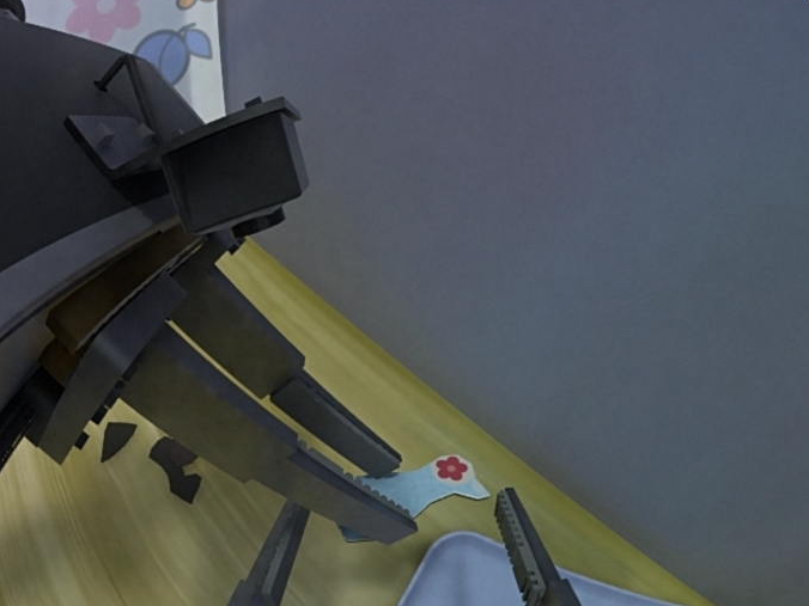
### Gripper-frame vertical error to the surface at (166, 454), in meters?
Down by 0.055 m.

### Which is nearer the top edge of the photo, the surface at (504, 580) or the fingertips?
The fingertips.

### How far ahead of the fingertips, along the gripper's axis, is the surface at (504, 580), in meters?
~0.061 m.

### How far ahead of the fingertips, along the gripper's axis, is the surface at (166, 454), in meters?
~0.102 m.

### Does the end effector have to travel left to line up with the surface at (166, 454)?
Yes.

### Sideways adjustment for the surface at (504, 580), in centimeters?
Right by 7.8 cm.

